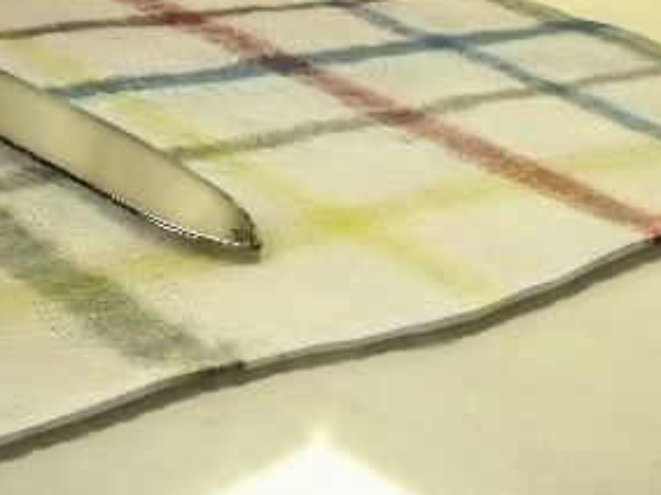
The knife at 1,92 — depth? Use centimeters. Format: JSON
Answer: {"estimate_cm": 21}
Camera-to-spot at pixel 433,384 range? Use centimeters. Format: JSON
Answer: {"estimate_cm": 16}
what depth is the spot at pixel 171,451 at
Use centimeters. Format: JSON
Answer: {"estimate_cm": 14}
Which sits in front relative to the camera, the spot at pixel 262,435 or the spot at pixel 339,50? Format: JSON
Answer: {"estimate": "spot at pixel 262,435"}
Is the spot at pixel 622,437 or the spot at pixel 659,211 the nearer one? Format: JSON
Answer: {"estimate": "spot at pixel 622,437"}
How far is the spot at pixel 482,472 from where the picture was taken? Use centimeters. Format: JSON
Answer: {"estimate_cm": 15}
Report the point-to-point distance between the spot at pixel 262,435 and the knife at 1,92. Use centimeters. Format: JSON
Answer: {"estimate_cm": 9}
